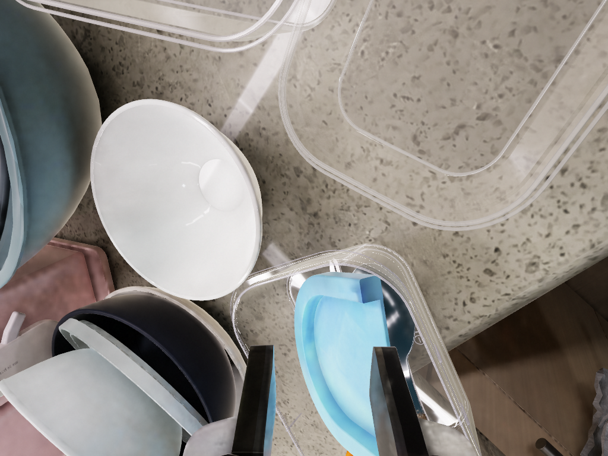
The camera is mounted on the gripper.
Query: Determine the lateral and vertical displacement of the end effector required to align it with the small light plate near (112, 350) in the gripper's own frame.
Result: left 5.2 inches, then down 3.2 inches
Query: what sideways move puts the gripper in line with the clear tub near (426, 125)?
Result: right 2.5 inches
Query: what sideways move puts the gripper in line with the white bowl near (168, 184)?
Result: left 4.2 inches
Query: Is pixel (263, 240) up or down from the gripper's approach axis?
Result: down
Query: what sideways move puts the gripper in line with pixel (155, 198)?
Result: left 4.5 inches
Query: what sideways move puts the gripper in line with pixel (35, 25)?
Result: left 6.4 inches
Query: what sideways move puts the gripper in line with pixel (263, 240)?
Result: left 1.5 inches
